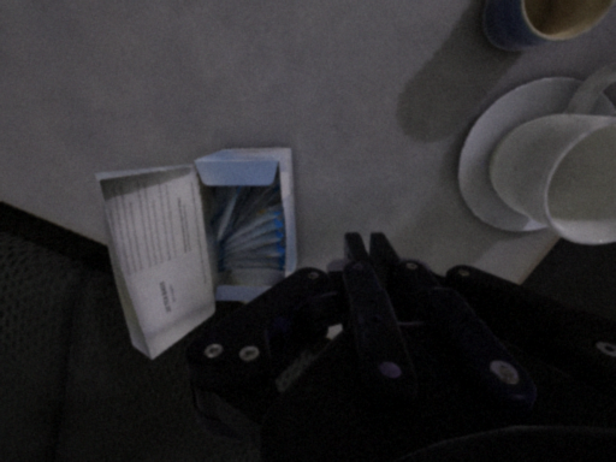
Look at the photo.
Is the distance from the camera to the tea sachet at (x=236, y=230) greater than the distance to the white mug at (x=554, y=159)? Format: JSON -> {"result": true}
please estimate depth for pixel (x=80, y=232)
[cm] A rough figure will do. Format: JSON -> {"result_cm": 37}
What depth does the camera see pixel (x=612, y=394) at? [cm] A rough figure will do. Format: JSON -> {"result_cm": 8}
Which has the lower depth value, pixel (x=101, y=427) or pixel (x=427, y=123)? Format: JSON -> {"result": "pixel (x=427, y=123)"}
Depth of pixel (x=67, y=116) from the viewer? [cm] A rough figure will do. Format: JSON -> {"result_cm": 32}
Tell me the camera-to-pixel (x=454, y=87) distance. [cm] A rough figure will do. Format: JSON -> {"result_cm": 29}
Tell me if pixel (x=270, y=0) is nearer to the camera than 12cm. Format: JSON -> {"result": false}
